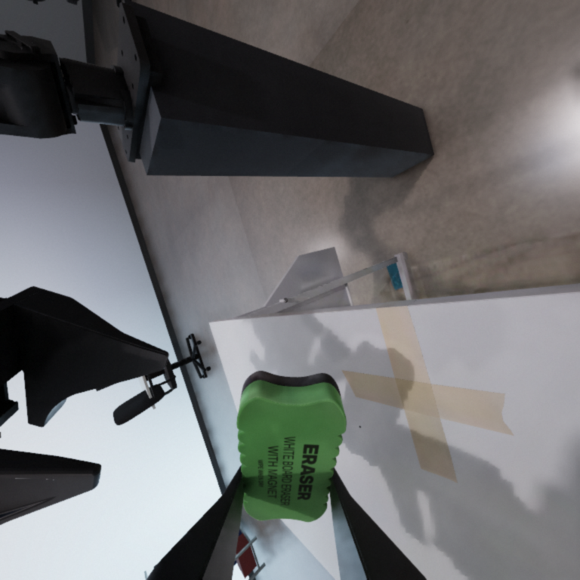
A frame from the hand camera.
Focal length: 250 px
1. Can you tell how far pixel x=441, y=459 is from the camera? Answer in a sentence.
The range from the camera to pixel x=441, y=459 is 175 millimetres.
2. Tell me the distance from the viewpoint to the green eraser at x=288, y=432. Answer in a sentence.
The camera is separated from the green eraser at x=288, y=432 by 127 millimetres.
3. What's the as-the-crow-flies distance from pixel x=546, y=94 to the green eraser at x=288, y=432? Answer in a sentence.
Going straight from pixel x=546, y=94 to the green eraser at x=288, y=432 covers 891 millimetres.
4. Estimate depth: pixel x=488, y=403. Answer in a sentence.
The camera is separated from pixel x=488, y=403 by 142 millimetres.
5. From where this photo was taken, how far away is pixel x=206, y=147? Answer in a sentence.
The distance between the lens and pixel x=206, y=147 is 386 millimetres.
